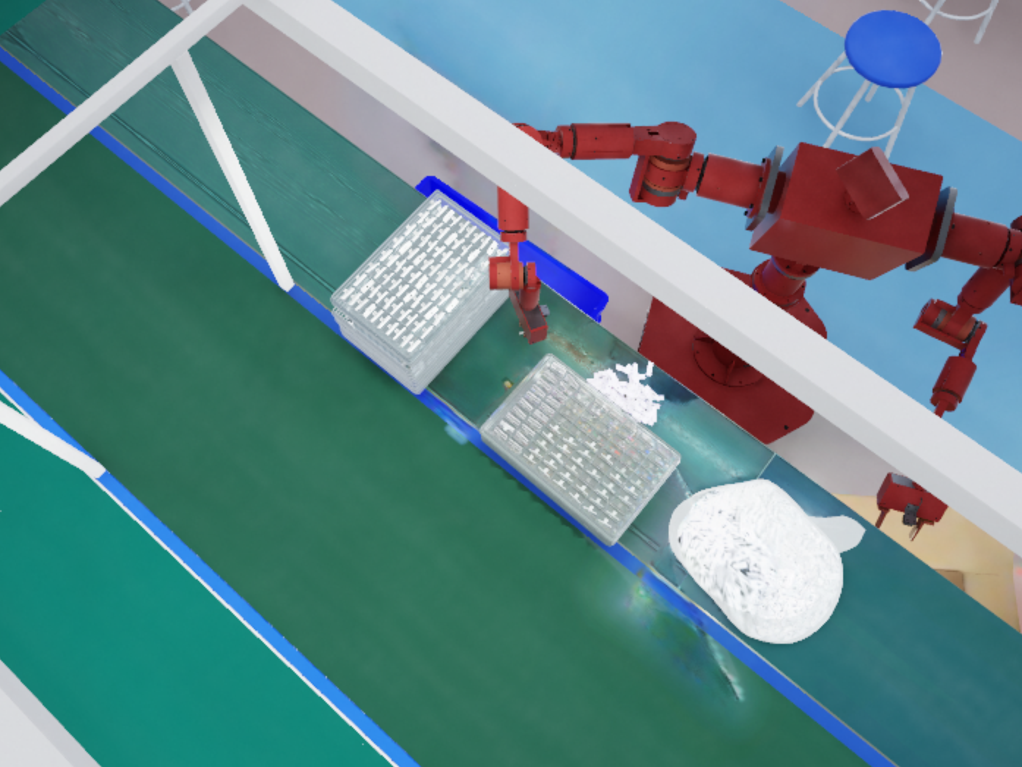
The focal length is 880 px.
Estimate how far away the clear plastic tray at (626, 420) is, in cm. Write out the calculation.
Real span ≈ 38.8 cm
Edge pixels: (513, 390), (649, 499)
Span in the image = √((649 - 513)² + (499 - 390)²) = 174 px
Depth = focal length · real span / span in the image = 880 · 38.8 / 174 = 196.2 cm
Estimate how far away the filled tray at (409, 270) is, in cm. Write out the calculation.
Real span ≈ 38.5 cm
Edge pixels: (368, 332), (475, 217)
Span in the image = √((475 - 368)² + (332 - 217)²) = 157 px
Depth = focal length · real span / span in the image = 880 · 38.5 / 157 = 215.8 cm
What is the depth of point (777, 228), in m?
1.825
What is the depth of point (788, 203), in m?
1.757
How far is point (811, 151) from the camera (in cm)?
176.2
